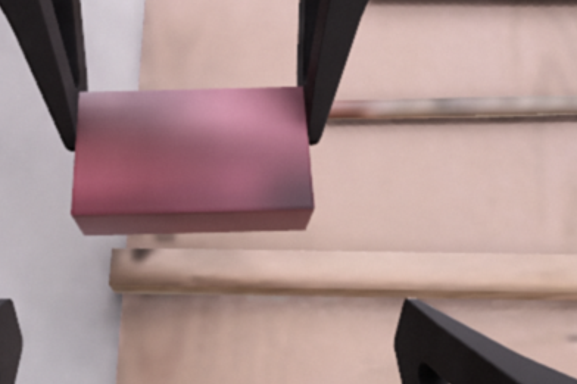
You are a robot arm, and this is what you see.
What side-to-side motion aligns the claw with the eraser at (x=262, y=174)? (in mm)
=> 13 to the right
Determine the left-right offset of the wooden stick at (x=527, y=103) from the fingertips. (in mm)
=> 169 to the right
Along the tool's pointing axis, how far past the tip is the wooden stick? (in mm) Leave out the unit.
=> 187
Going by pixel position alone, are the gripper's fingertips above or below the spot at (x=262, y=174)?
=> Below.
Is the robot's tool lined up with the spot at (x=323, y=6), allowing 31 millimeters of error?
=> No.
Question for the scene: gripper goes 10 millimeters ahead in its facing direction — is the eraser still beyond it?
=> Yes.
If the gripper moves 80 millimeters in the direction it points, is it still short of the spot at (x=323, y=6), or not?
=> No.
